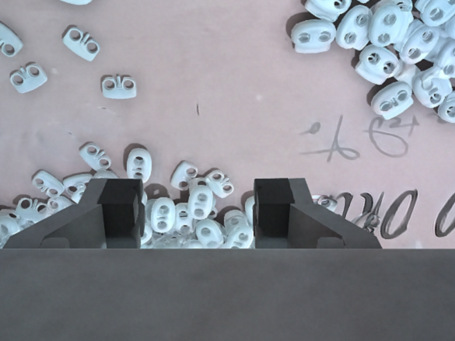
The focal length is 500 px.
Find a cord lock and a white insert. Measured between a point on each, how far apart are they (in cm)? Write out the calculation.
Cord lock: pixel (401, 99), depth ≈ 26.5 cm
White insert: pixel (121, 89), depth ≈ 26.2 cm
Gap in the image plane ≈ 14.9 cm
Depth gap = 26.5 − 26.2 = 0.3 cm
Total distance = √(gap in the image plane² + depth gap²) = √(14.9² + 0.3²) = 14.9 cm
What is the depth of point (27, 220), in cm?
29.9
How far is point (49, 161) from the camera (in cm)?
28.5
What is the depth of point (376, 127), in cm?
28.0
